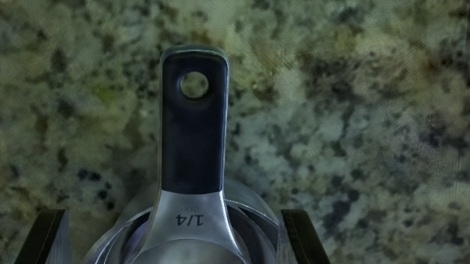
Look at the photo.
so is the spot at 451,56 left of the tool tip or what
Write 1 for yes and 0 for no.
0
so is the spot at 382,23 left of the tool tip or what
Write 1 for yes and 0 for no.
0
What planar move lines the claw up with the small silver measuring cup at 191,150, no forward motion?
6 millimetres to the right, 3 millimetres up
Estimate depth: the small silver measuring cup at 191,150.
about 201 millimetres
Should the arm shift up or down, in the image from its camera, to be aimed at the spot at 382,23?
up
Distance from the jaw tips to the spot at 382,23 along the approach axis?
about 116 millimetres
